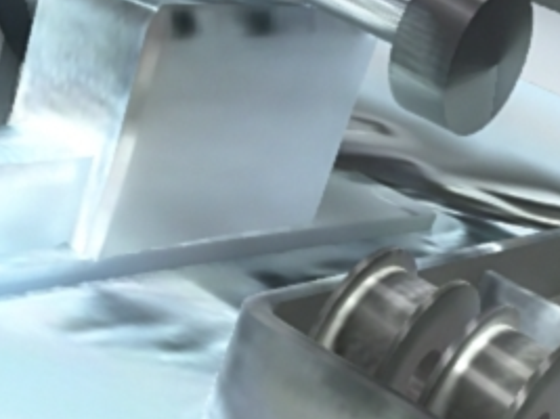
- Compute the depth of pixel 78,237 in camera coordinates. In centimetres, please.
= 15.7
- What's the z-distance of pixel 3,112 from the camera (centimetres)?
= 20.0
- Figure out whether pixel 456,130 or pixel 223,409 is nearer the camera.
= pixel 223,409
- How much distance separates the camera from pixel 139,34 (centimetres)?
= 15.0
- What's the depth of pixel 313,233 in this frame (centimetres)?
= 20.3
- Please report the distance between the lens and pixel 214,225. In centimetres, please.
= 17.9
